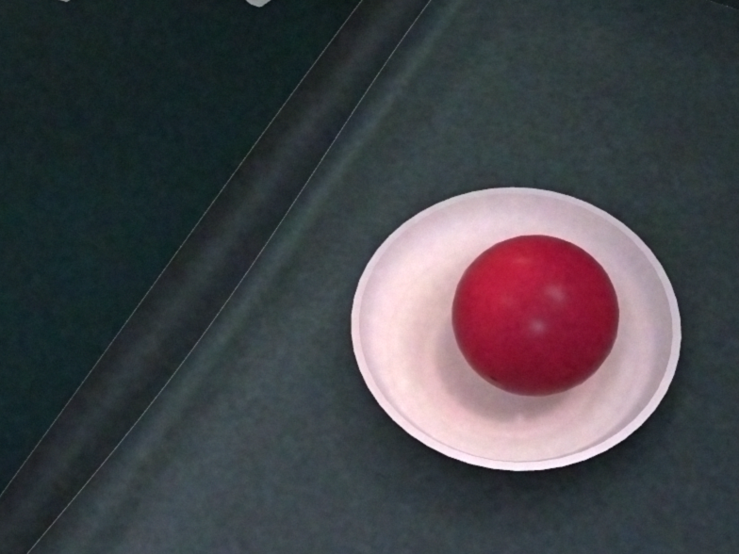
Prompt: How far is pixel (631, 303) from where the picture was taken?
Response: 29.8 cm or so.

Prompt: Is pixel (428, 288) located more distant from the camera compared to the red ball near (537, 325)? Answer yes or no.
Response: Yes

Prompt: Which is closest to the camera between pixel (554, 334) and pixel (521, 194)?
Response: Pixel (554, 334).

Prompt: How far away from the viewer does pixel (415, 399) sit?
Response: 29.3 cm.

